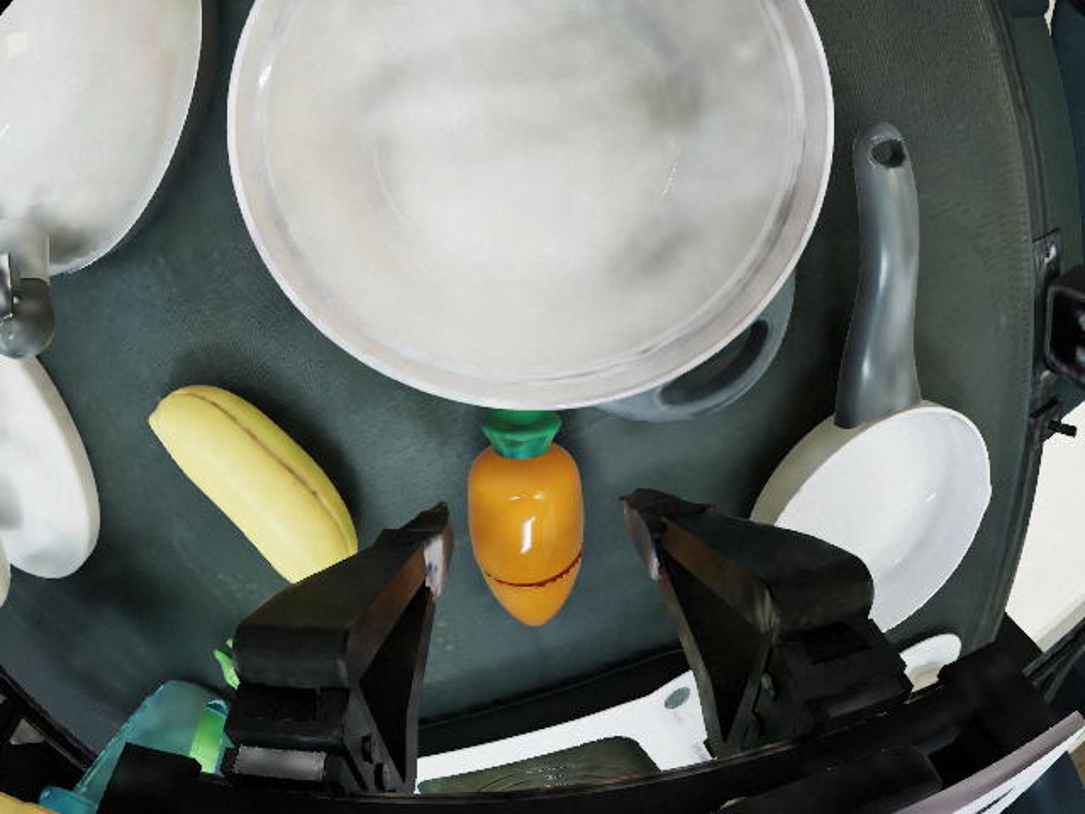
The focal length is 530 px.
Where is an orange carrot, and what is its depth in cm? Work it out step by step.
Pixel: (533, 518)
Endpoints: (467, 496), (581, 496)
Size in the image = 581 - 467 = 114 px
Actual size: about 3.2 cm
Distance from the camera = focal length * actual size / size in the image = 530 * 3.2 / 114 = 14.9 cm
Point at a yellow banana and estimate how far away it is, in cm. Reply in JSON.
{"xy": [236, 457], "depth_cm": 13.3}
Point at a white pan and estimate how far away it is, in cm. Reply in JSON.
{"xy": [926, 468], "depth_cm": 18.8}
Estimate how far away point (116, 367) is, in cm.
14.7
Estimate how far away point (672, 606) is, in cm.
12.4
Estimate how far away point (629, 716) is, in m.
0.189
